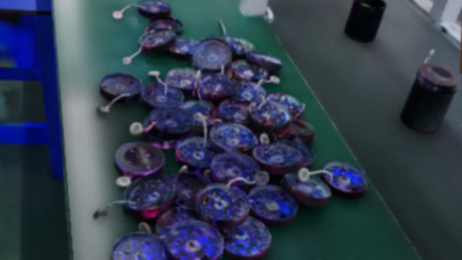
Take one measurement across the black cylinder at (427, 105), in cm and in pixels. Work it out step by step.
Real span ~ 6.1 cm
Opposite edges: (407, 97), (445, 114)
Apparent span = sqrt((445 - 407)**2 + (114 - 97)**2) = 42 px
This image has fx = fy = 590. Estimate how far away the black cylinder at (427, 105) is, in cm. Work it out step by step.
Depth = focal length * real span / apparent span = 590 * 6.1 / 42 = 85.7 cm
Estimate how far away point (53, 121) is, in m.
1.724
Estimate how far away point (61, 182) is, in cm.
183.0
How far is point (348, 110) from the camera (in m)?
0.913
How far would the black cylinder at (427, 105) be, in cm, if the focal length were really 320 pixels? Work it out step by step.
Depth = focal length * real span / apparent span = 320 * 6.1 / 42 = 46.5 cm
